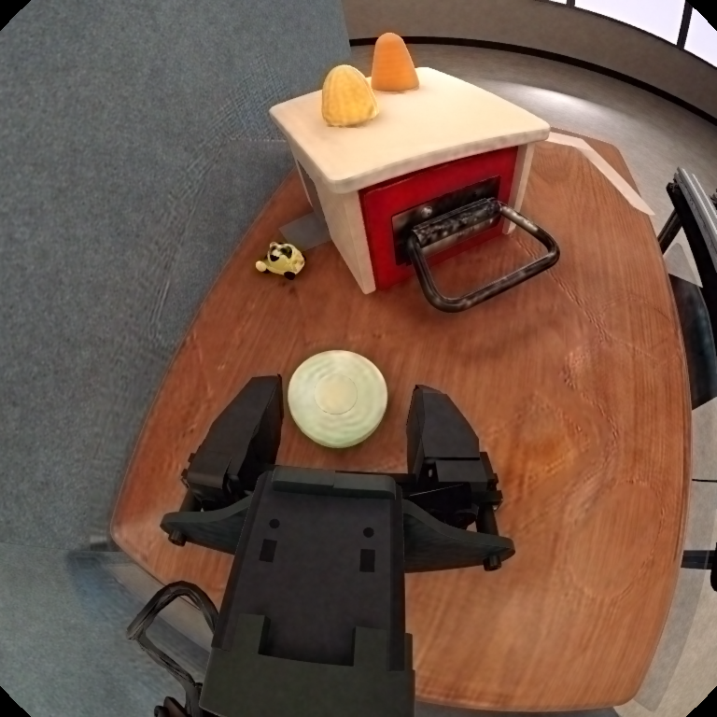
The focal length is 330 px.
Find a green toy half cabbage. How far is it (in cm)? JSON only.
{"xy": [342, 400], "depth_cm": 16.5}
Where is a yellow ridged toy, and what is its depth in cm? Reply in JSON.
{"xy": [346, 82], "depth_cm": 14.1}
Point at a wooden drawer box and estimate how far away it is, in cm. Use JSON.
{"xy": [402, 121], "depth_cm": 15.9}
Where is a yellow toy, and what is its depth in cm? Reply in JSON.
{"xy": [285, 265], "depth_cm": 23.6}
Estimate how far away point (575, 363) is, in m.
0.185
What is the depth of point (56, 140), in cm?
10.3
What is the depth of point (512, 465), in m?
0.167
